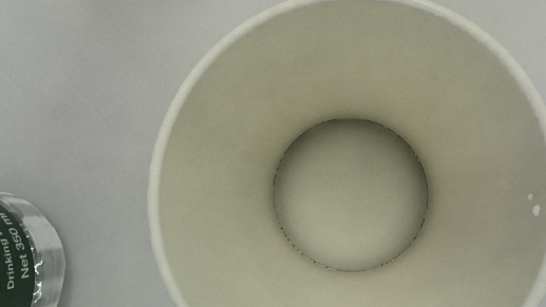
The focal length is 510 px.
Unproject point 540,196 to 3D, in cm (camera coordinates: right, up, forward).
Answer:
(4.8, -0.8, 9.2)

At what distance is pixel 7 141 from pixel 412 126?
15.6 cm

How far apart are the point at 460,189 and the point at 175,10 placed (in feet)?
0.41

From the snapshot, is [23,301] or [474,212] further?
[23,301]

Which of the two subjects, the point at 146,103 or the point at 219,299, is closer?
the point at 219,299

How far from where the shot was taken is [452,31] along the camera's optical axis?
94 mm

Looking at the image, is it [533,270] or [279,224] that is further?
[279,224]

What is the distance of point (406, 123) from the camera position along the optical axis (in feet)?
0.50

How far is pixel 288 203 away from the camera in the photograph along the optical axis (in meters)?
0.17

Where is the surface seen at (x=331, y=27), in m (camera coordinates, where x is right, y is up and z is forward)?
(0.012, 0.027, 0.107)

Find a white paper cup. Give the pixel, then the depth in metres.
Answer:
[397,123], 0.158 metres

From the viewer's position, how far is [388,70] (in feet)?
0.41

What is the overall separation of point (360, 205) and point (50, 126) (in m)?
0.12

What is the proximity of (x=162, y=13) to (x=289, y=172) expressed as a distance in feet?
0.27

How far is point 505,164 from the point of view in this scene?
106mm

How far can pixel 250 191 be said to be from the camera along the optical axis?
151 millimetres

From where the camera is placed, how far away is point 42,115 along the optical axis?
0.20 metres

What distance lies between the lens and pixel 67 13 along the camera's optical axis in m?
0.20
